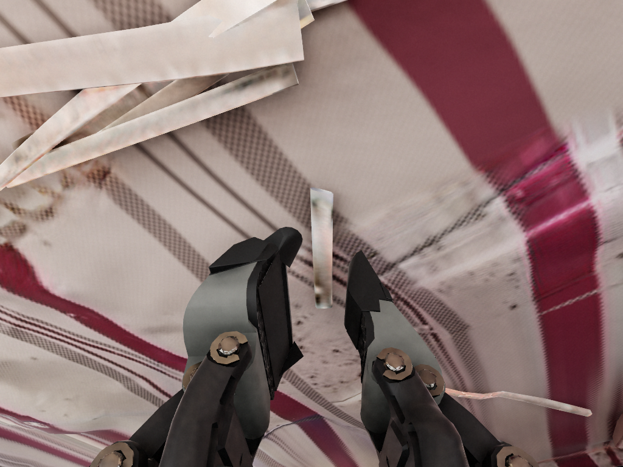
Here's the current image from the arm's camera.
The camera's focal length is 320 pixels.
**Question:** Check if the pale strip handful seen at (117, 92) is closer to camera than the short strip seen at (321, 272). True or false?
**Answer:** true

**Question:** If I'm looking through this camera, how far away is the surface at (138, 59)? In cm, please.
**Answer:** I'd say 7.9 cm.

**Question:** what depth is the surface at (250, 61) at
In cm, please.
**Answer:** About 7.8 cm.

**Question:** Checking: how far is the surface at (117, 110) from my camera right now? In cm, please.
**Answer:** 10.2 cm from the camera.

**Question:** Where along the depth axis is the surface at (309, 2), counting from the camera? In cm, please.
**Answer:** Approximately 8.3 cm.

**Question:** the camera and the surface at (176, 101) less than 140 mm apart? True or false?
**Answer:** true

